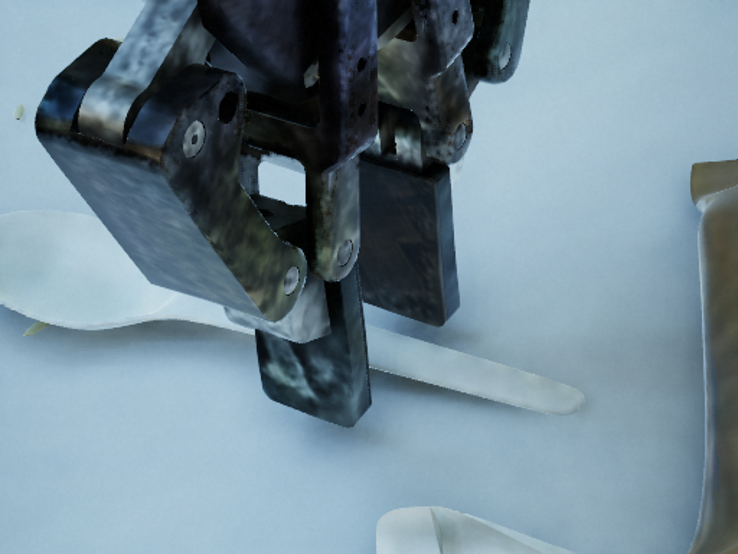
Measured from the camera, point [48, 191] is 61 cm away.
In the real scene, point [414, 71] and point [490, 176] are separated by 9 cm, point to point.
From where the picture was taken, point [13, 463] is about 52 cm away.
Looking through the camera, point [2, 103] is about 65 cm away.
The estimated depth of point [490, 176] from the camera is 58 cm.
